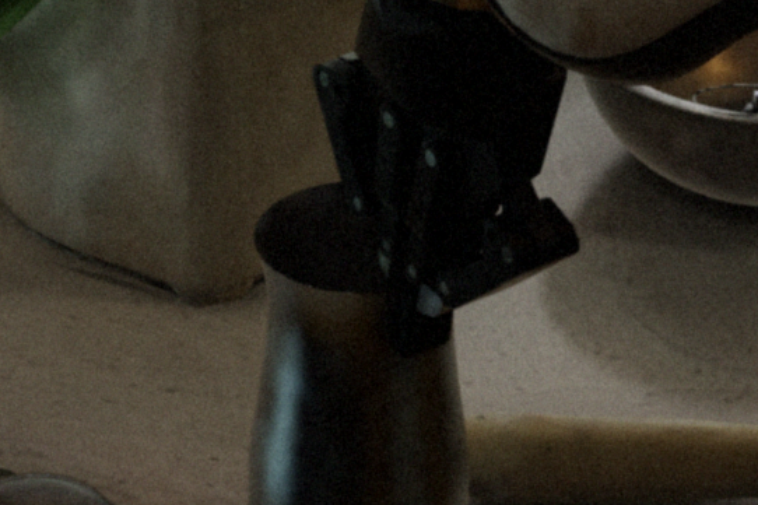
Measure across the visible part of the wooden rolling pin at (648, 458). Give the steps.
Physical size: about 3.4 cm
Endpoints: (648, 418), (648, 500)
Apparent size = 500 - 418 = 82 px
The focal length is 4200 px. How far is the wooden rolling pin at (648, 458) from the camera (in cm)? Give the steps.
Distance from the camera = focal length * physical size / apparent size = 4200 * 3.4 / 82 = 174.1 cm
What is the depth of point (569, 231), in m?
1.465
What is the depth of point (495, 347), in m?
1.845
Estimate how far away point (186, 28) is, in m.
1.773
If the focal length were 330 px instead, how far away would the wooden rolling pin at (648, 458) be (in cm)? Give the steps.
Distance from the camera = focal length * physical size / apparent size = 330 * 3.4 / 82 = 13.7 cm
